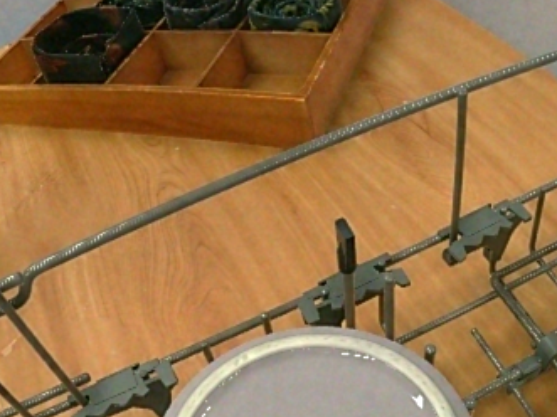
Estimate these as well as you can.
### How far is the dark rolled cloth located at (78,49) away from the black rolled cloth located at (201,4)?
122 mm

### Camera distance of the black rolled cloth located at (201,4)?
574 mm

### Which is more close to camera, the spot at pixel (15,337) or the dark rolled cloth located at (78,49)?
the spot at pixel (15,337)

### is the spot at pixel (263,411) more distant from the lens than the spot at pixel (433,47)
Answer yes or no.
no

### How far away from the viewer does the spot at pixel (374,5) sit?
570 mm

